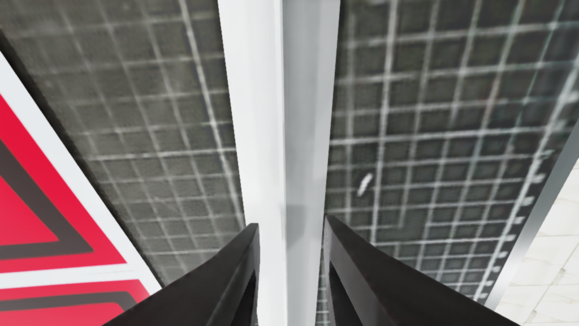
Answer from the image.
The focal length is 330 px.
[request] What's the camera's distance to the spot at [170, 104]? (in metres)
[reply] 0.097 metres.
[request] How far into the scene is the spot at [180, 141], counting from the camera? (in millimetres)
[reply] 105 millimetres.
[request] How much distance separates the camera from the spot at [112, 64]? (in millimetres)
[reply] 90 millimetres.
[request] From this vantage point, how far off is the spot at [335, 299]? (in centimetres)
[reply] 8.9 centimetres.
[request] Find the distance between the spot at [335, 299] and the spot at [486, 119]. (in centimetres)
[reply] 6.8 centimetres.
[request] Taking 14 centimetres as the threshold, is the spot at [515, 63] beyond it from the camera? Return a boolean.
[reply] False
